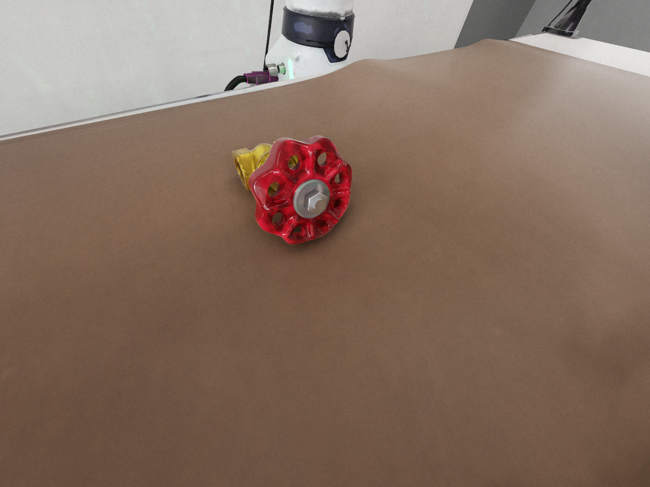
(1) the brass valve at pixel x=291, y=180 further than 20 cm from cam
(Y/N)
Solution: N.
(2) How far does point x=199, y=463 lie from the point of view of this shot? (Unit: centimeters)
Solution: 7.0 cm.
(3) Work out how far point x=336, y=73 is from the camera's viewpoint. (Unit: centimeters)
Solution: 29.0 cm.
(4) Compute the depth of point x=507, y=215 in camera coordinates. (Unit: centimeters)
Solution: 13.9 cm.
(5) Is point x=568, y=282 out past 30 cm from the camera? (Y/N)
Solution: N.
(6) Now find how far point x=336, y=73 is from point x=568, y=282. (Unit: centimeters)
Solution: 33.0 cm.
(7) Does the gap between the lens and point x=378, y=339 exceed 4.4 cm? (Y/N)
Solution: Y.
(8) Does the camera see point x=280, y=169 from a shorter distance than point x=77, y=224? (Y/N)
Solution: Y.
